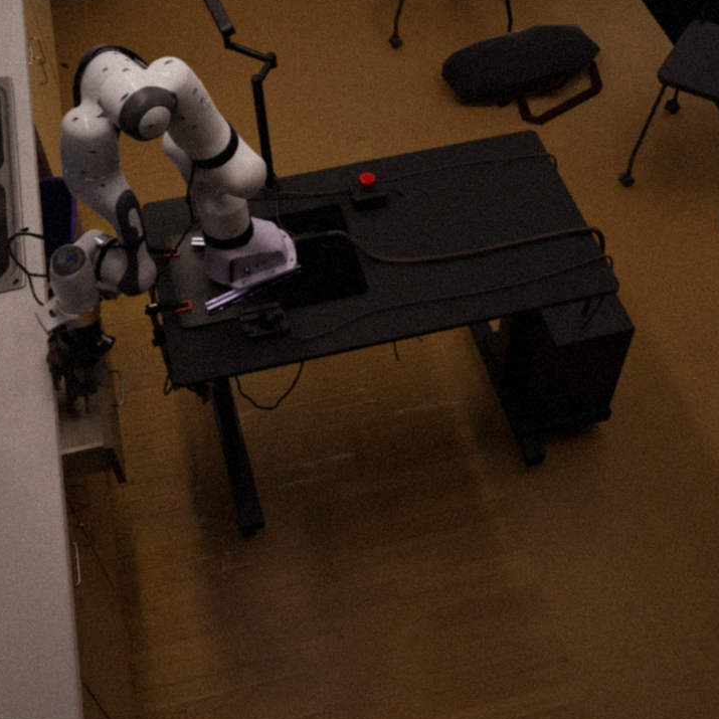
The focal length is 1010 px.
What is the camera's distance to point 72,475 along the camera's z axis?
2.297 metres

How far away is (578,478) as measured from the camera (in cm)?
307.2

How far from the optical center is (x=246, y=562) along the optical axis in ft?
9.598

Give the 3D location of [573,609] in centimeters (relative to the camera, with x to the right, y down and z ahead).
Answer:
(59.9, 70.0, 282.2)

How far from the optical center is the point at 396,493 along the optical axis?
3052mm

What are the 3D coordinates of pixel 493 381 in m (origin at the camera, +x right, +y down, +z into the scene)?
(0.426, 0.071, 3.216)

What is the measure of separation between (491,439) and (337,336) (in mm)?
968

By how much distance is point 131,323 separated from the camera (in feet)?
11.366

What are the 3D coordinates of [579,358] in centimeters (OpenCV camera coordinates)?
(61.6, -0.3, 282.3)

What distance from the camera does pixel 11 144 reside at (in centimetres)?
272.1

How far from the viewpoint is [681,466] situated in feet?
10.139

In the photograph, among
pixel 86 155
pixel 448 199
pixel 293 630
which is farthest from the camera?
pixel 293 630

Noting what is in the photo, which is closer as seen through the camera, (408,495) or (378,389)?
(408,495)

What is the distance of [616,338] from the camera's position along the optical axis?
279.1 centimetres

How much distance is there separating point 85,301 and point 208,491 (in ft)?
3.672

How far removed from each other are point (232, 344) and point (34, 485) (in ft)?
1.795

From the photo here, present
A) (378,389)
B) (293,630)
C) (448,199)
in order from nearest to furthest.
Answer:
1. (448,199)
2. (293,630)
3. (378,389)

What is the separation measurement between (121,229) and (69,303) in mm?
207

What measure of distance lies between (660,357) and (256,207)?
149.9cm

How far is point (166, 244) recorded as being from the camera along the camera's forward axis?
2.532 metres

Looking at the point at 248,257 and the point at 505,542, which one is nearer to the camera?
the point at 248,257

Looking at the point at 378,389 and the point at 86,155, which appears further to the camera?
the point at 378,389

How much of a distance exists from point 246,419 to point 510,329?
89.2 centimetres
